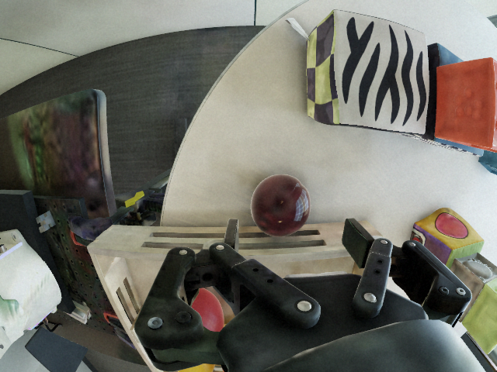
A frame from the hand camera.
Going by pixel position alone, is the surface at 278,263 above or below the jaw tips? below
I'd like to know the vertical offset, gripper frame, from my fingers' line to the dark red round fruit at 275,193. 0.021 m up
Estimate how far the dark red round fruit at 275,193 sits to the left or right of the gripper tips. 0.012 m to the left
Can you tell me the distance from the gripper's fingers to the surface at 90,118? 0.280 m
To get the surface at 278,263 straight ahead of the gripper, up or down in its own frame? down
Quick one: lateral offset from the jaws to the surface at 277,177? 0.009 m to the left
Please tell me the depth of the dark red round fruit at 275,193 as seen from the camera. 0.177 m
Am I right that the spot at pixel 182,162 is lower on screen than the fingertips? no
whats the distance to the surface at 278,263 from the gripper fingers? 0.092 m
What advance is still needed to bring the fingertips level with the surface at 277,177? 0.030 m
